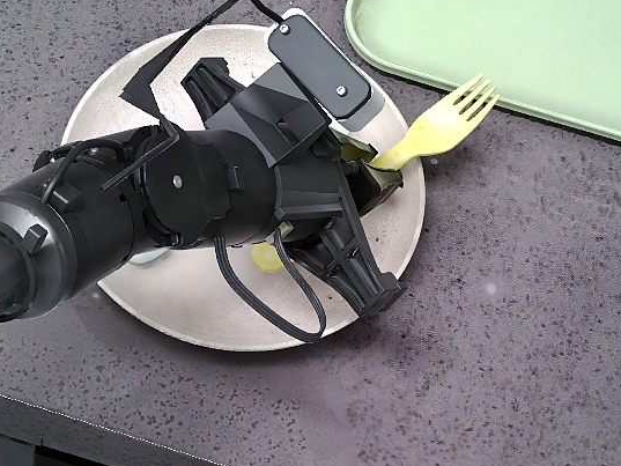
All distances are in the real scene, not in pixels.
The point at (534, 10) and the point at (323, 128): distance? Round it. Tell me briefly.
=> Around 1 ft.
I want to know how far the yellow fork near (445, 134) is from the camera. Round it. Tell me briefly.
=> About 5 ft.
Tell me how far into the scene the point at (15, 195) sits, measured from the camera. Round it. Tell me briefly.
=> It's about 4 ft away.
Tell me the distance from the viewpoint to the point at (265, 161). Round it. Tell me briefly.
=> 5 ft.
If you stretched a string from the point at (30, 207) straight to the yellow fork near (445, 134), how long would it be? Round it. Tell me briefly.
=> ~1 ft
